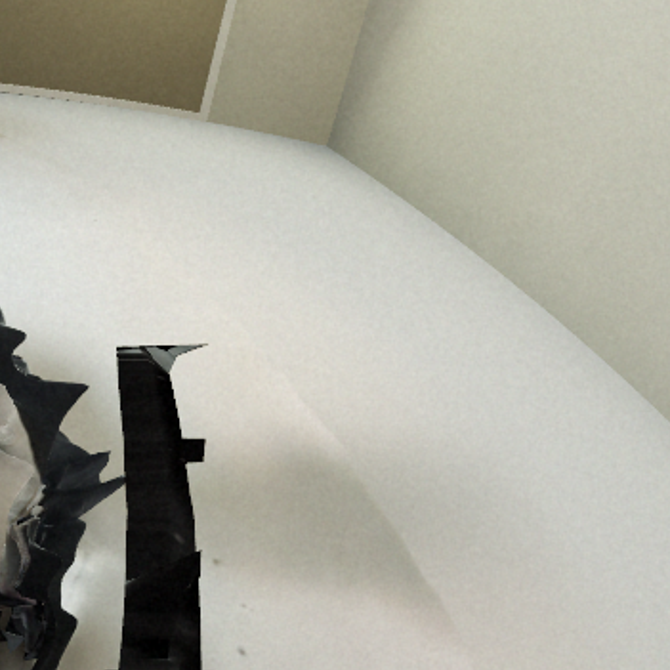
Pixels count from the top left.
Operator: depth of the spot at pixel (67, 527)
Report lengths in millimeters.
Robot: 478mm
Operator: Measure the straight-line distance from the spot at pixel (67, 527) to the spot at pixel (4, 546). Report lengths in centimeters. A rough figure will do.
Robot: 10cm
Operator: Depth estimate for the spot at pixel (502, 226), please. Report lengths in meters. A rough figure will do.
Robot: 1.87m
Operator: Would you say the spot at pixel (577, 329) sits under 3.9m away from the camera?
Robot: yep
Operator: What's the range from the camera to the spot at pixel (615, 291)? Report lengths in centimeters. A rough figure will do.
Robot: 150cm
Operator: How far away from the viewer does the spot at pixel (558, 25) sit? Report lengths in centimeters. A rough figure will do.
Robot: 165cm
